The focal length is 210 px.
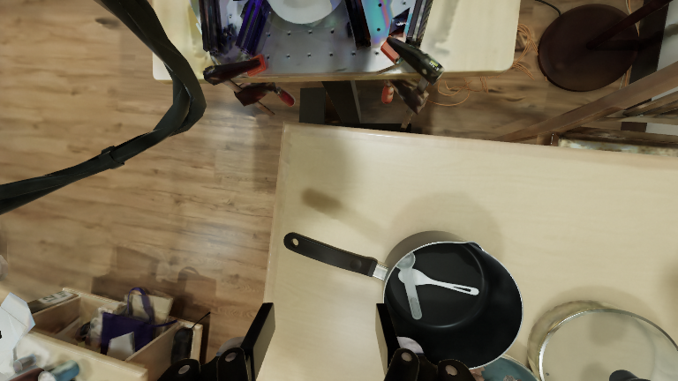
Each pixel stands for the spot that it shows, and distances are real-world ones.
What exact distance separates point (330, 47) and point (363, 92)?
0.876 meters

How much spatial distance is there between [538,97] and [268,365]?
1.541 metres

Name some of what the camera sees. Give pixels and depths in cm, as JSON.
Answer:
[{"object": "floor lamp", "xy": [600, 45], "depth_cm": 97.8}, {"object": "black pot", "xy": [496, 321], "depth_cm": 36.2}, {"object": "measuring spoon", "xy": [406, 266], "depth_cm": 41.6}]

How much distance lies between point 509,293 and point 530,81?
120.7cm

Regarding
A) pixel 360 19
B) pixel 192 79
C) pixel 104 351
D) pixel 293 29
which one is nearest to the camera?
pixel 192 79

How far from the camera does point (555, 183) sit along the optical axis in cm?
38.2

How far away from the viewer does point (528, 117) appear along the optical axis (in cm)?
106.2

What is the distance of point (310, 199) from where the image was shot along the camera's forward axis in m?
0.457

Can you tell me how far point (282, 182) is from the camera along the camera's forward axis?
46.6 centimetres

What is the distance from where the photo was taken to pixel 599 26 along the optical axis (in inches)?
38.49

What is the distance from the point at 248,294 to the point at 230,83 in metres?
1.312

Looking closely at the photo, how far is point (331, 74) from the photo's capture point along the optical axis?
38.5 centimetres

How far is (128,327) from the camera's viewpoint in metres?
1.200

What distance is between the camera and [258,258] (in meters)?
1.326

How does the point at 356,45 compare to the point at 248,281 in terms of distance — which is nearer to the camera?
the point at 356,45

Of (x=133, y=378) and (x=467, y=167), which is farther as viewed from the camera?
(x=133, y=378)

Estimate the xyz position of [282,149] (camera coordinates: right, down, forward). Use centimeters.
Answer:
(-12.2, -8.9, 46.3)

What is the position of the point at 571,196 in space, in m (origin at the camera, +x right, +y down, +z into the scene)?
(0.414, 0.010, 0.379)
